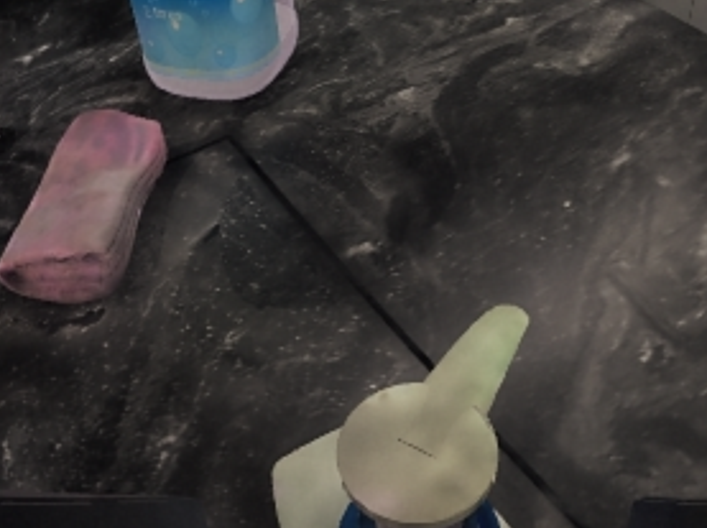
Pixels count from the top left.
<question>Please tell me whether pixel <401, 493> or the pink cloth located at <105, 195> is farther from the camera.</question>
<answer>It's the pink cloth located at <105, 195>.</answer>
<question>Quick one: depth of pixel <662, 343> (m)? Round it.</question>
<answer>Looks like 0.35 m.</answer>
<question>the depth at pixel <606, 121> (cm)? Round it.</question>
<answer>The depth is 48 cm.</answer>
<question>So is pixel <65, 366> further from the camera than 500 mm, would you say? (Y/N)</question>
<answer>N</answer>
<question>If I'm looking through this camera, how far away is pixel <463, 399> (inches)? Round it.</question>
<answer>The camera is 4 in from pixel <463, 399>.</answer>
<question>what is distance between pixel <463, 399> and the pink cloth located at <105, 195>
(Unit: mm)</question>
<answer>About 359 mm, straight-line.</answer>
